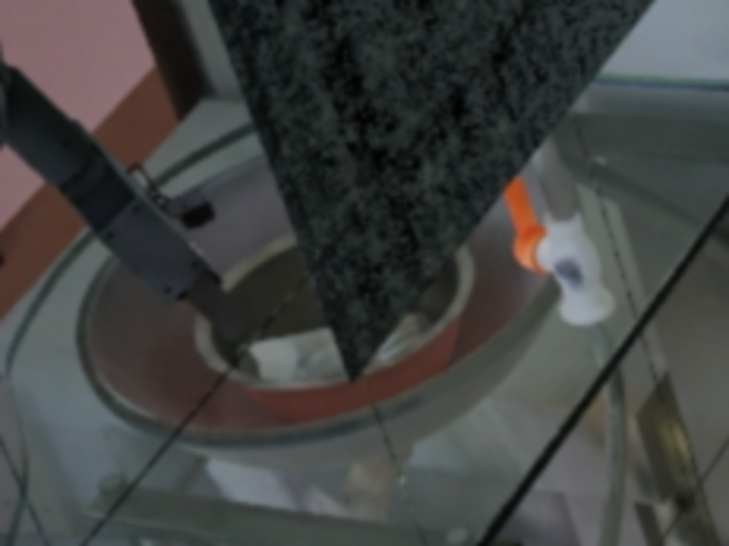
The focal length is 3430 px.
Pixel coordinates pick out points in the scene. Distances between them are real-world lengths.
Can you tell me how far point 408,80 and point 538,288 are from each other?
486mm

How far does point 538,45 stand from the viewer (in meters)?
2.373

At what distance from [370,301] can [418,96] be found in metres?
0.141

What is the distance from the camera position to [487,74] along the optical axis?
2.323m

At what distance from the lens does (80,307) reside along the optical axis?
275.7 centimetres

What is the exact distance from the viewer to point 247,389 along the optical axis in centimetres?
269.2

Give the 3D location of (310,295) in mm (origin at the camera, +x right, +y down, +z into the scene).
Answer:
(-44, 18, 2812)

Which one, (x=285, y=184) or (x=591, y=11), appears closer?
(x=285, y=184)

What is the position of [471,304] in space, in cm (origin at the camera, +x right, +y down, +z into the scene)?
(8.7, 2.6, 277.8)

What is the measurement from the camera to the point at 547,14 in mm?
2381

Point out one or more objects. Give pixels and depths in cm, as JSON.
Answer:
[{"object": "tap", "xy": [566, 225], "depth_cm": 249.1}]

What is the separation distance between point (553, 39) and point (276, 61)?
327 millimetres

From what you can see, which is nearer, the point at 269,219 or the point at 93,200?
the point at 93,200

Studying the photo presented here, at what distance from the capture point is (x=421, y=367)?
8.737 ft

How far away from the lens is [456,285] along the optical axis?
2733 mm

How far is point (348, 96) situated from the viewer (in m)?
2.190

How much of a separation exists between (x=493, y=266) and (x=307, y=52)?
2.155 ft

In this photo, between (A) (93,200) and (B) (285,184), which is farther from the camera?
(A) (93,200)
